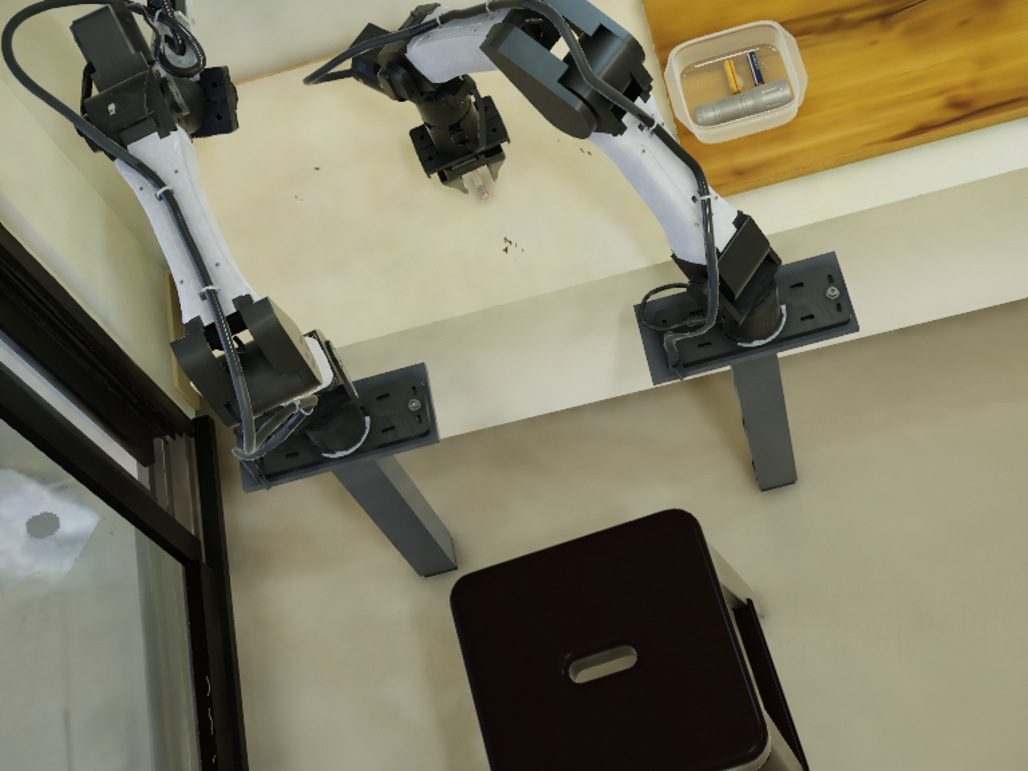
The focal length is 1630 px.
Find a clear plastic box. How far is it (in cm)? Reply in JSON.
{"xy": [704, 80], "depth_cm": 185.8}
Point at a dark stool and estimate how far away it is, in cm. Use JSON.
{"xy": [637, 608], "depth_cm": 163.9}
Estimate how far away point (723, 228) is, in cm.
158.6
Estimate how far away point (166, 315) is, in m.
2.34
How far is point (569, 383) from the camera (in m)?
2.03
